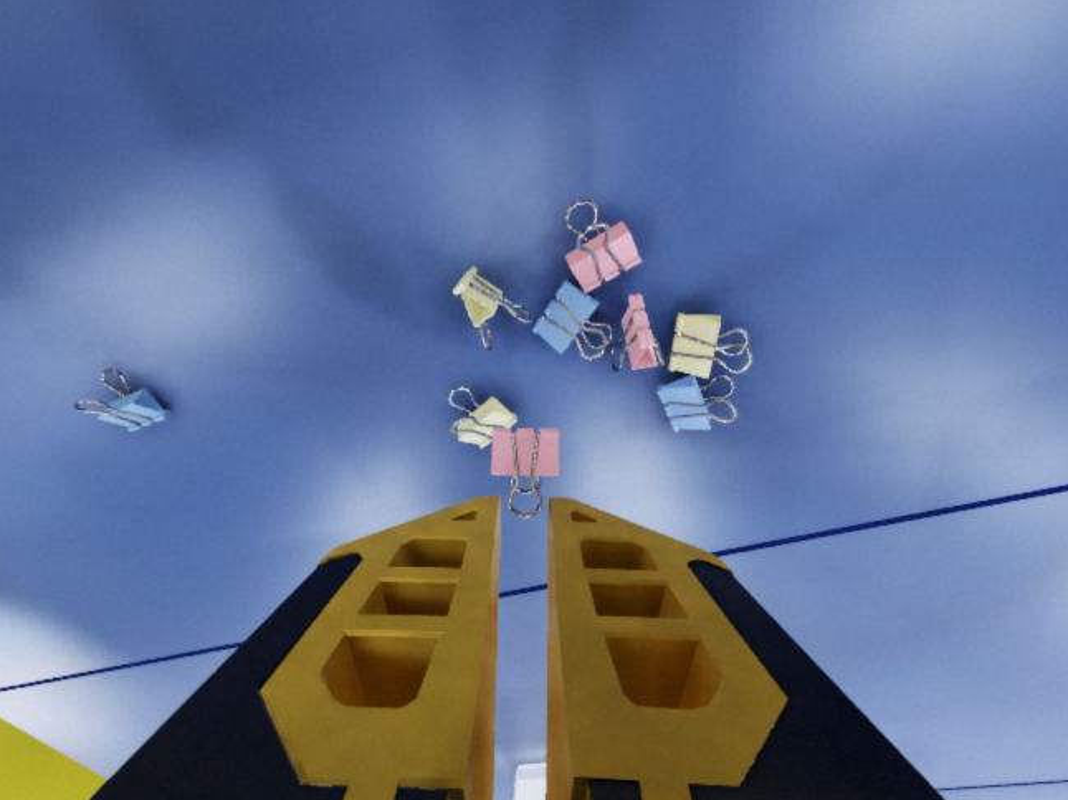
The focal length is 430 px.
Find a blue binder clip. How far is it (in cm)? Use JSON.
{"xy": [566, 321], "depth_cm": 10.3}
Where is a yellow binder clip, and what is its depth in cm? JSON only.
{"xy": [703, 346], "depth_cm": 10.3}
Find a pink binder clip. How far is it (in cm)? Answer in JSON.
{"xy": [524, 452], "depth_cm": 9.2}
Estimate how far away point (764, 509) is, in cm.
13.6
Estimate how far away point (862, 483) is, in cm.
12.8
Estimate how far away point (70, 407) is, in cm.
13.2
